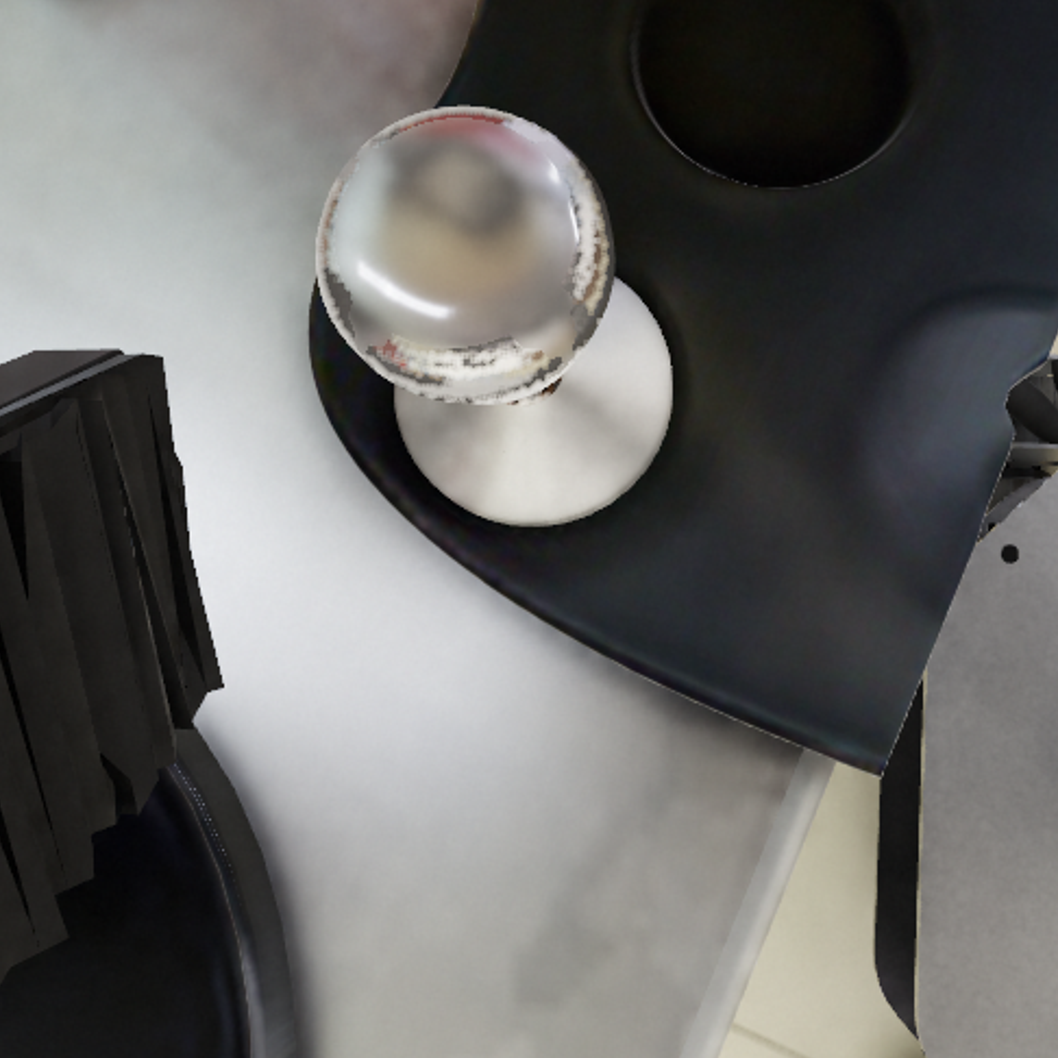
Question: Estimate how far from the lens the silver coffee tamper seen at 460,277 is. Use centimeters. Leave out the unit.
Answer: 14.8

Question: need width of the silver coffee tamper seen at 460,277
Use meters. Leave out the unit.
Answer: 0.037

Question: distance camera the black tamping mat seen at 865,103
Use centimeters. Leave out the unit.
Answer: 24.1

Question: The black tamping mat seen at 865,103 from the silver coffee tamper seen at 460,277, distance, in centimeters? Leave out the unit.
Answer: 13.2

